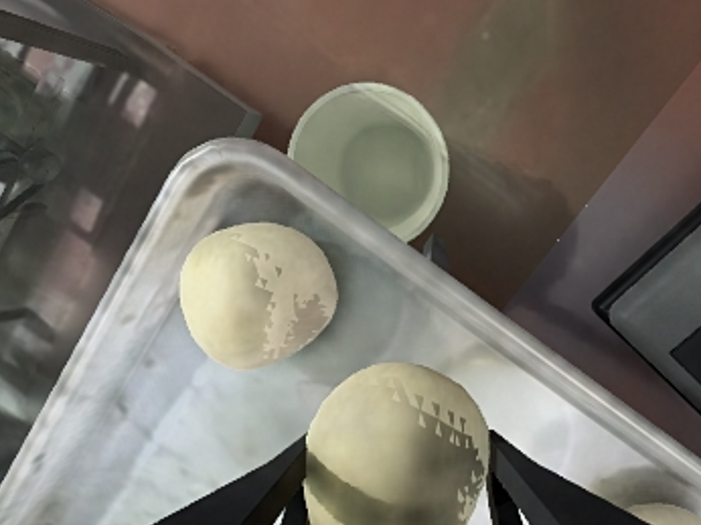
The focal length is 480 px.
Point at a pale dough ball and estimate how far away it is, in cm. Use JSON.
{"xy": [227, 278], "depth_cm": 17.0}
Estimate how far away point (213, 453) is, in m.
0.25
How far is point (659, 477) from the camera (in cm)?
23.5
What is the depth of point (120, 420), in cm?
24.6
